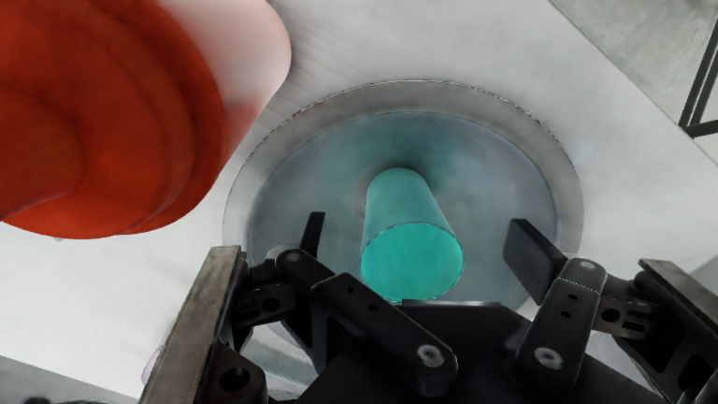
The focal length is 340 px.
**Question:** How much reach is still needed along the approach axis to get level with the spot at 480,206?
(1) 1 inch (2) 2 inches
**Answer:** (1) 1 inch

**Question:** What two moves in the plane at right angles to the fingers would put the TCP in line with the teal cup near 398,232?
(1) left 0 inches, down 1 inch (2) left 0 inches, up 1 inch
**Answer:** (1) left 0 inches, down 1 inch

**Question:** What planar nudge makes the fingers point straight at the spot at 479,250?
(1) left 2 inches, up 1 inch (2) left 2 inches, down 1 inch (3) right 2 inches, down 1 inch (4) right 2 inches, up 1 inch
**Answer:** (3) right 2 inches, down 1 inch

